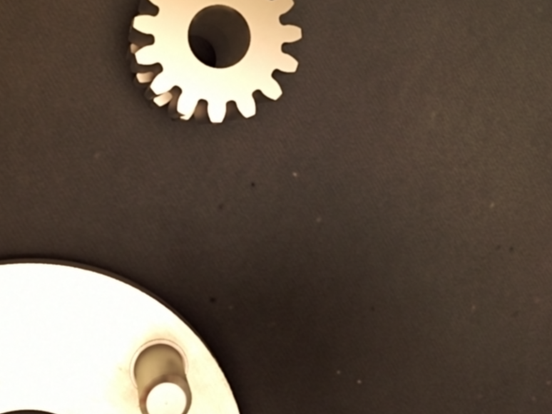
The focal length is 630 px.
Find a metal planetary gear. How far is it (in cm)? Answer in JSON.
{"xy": [225, 85], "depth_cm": 15.4}
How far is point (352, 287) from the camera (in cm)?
21.4
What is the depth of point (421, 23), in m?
0.22
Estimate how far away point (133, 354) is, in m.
0.19
